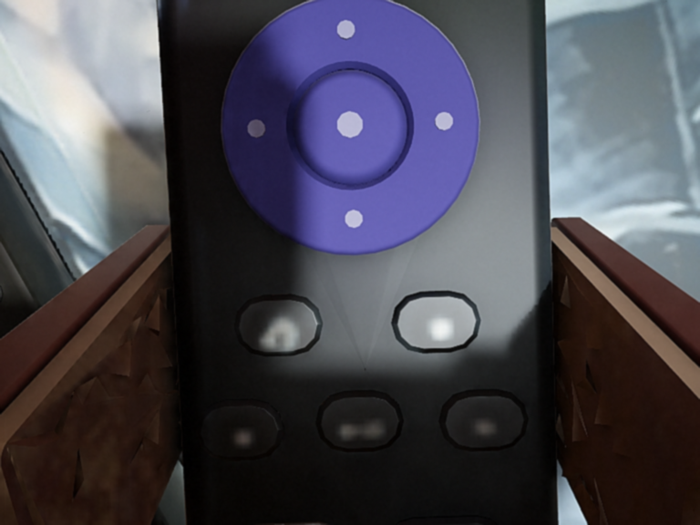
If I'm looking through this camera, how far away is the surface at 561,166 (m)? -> 0.114 metres.
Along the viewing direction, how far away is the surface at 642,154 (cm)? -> 11.4 centimetres.
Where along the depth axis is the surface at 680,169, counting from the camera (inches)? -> 4.5 inches.
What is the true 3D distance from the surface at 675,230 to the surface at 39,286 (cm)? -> 12.6 centimetres.
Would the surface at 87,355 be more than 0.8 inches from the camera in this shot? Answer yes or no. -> Yes.
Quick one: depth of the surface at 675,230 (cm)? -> 11.5 centimetres.
